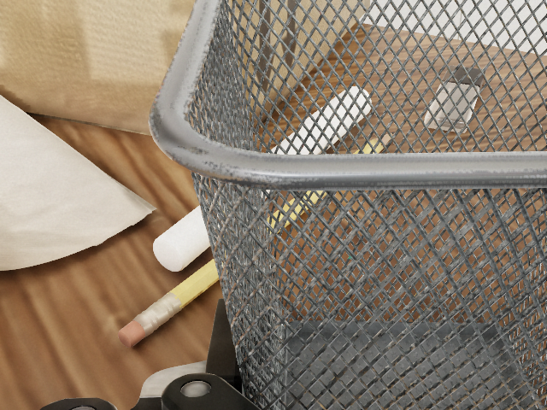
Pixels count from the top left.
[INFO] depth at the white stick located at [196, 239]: 23.3 cm
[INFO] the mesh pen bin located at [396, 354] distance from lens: 19.2 cm
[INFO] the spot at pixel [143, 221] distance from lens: 26.3 cm
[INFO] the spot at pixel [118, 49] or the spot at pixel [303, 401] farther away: the spot at pixel [118, 49]
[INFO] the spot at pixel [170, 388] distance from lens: 11.1 cm
